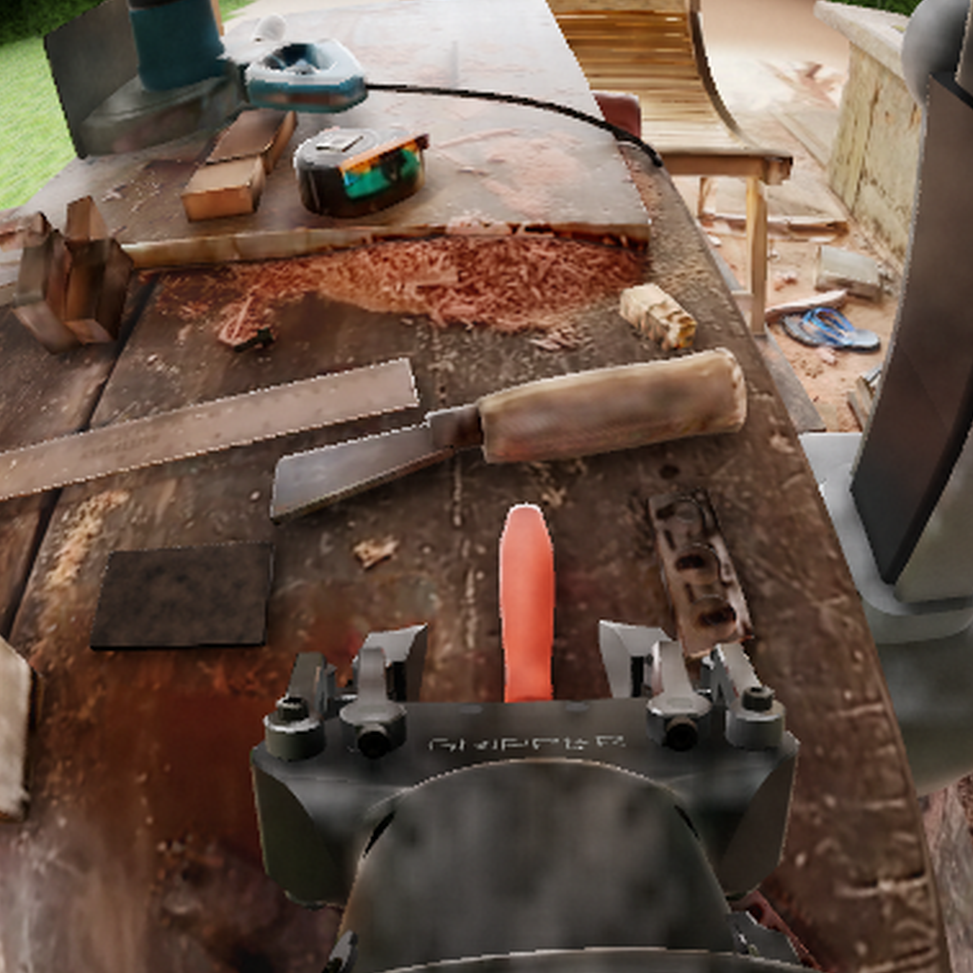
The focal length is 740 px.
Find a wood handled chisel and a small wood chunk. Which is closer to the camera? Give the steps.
Wood handled chisel: pixel (662, 400), depth ≈ 32.2 cm
Small wood chunk: pixel (657, 312), depth ≈ 39.4 cm
Comparison: 32.2 < 39.4
Answer: wood handled chisel
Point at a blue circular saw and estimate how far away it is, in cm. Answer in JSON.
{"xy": [129, 75], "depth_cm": 69.8}
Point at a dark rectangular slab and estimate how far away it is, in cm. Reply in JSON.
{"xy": [191, 613], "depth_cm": 29.6}
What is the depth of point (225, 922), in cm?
21.3
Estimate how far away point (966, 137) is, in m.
0.435
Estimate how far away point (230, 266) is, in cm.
48.9
